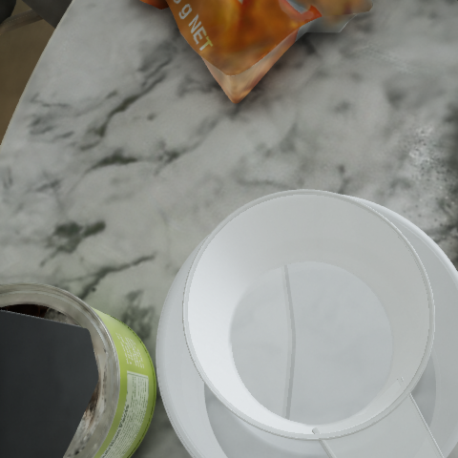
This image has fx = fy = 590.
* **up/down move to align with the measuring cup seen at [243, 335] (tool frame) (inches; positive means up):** -1
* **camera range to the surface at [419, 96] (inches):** 13
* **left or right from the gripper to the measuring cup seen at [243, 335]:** left
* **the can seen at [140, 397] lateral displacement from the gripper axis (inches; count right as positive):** -3
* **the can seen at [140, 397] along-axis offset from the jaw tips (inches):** 4
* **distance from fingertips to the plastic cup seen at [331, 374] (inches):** 2
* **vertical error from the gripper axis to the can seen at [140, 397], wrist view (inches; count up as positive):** -5
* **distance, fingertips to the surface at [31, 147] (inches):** 11
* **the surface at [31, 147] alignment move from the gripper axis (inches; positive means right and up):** [-6, -2]
